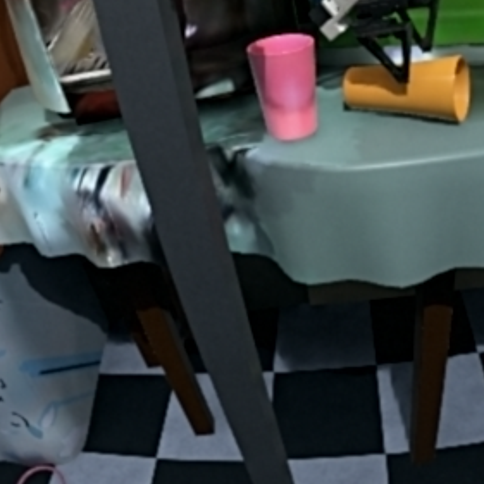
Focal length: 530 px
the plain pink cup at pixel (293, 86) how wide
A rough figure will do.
7 cm
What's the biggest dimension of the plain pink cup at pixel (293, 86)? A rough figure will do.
13 cm
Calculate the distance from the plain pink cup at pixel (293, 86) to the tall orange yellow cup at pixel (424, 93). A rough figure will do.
15 cm
